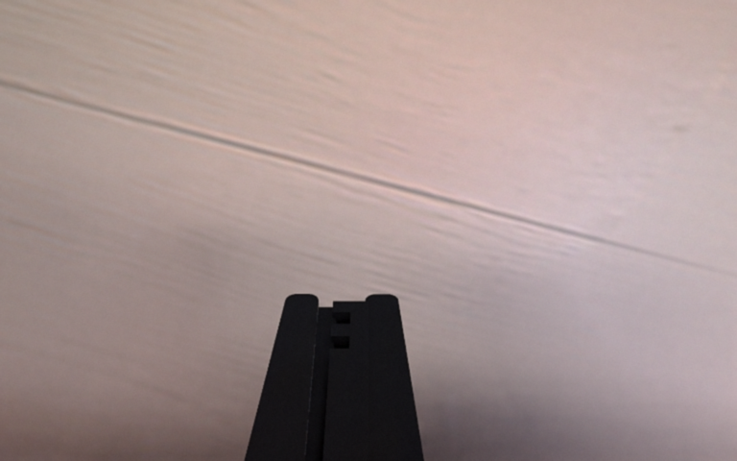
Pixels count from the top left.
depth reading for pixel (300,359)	78 mm.
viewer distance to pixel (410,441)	69 mm.
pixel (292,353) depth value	79 mm.
